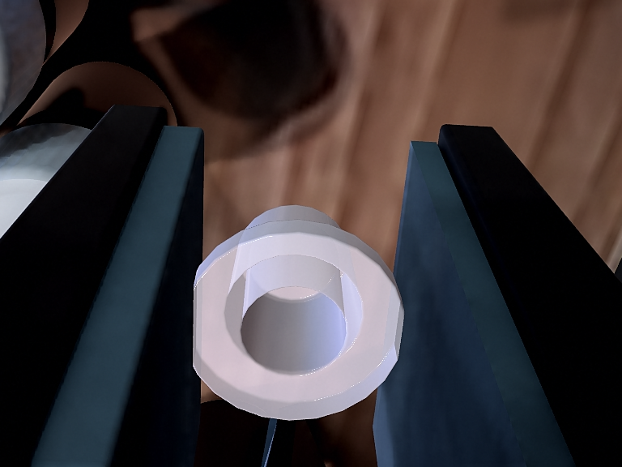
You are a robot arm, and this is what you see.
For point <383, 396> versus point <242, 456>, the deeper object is point <242, 456>.
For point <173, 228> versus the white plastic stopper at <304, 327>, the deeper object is the white plastic stopper at <304, 327>.
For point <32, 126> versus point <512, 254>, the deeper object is point <32, 126>.
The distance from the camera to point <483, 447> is 3.9 cm.
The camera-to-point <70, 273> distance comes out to 4.1 cm.
